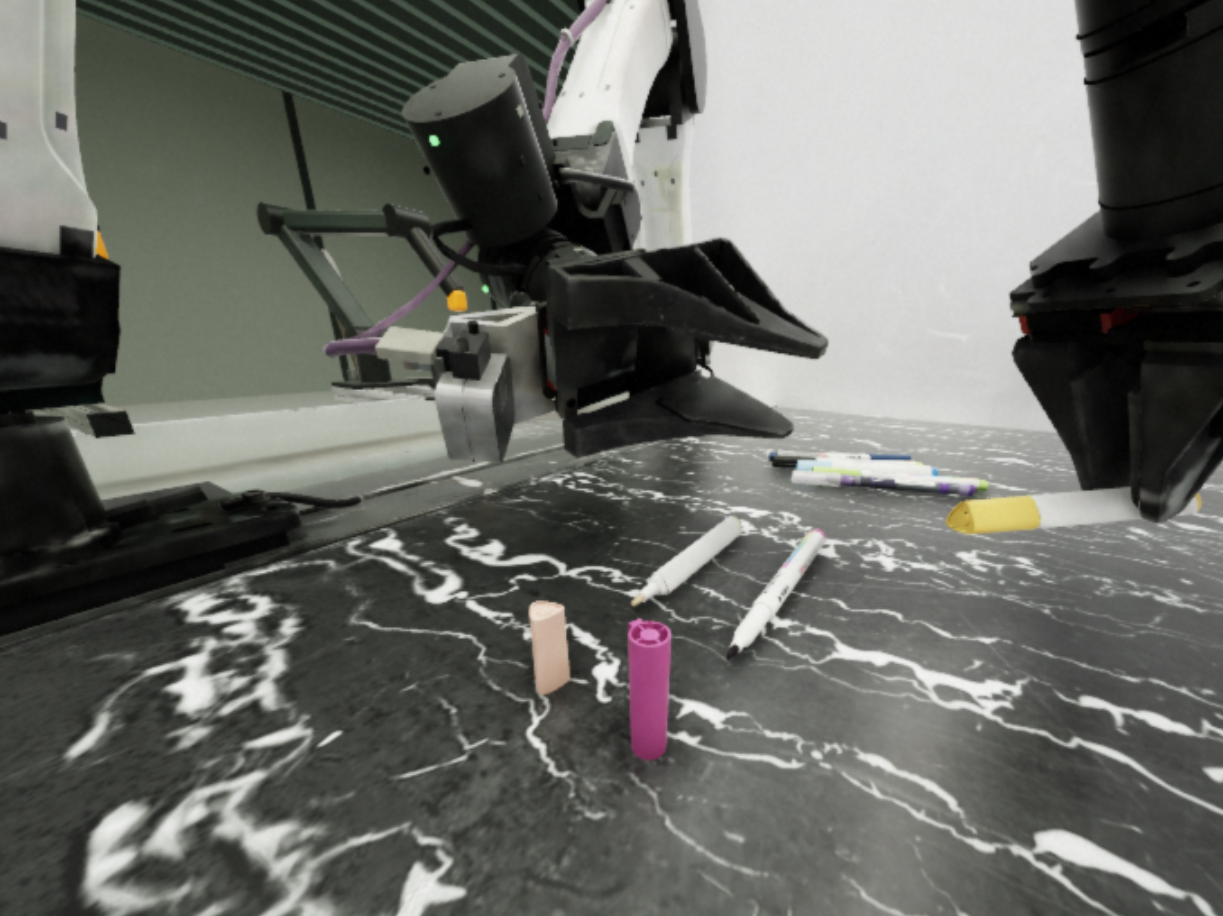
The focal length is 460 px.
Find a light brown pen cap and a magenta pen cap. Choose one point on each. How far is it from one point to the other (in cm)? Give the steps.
Light brown pen cap: at (552, 624), depth: about 15.1 cm
Magenta pen cap: at (652, 684), depth: about 12.3 cm
Offset in the image plane: about 3.4 cm
Depth offset = 15.1 - 12.3 = 2.8 cm
Straight-line distance = sqrt(offset in the image plane^2 + depth offset^2) = sqrt(3.4^2 + 2.8^2) = 4.4 cm
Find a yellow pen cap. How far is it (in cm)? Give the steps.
Pixel: (1003, 511)
Edge pixels: (945, 519), (1038, 511)
Apparent span = sqrt((1038 - 945)^2 + (519 - 511)^2) = 93 px
Real span: about 3.2 cm
Distance = focal length * real span / apparent span = 460 * 3.2 / 93 = 15.8 cm
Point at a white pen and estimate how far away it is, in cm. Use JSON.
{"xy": [1121, 502], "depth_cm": 17.6}
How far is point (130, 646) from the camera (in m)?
0.177
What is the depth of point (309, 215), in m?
0.936
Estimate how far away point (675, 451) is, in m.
0.504
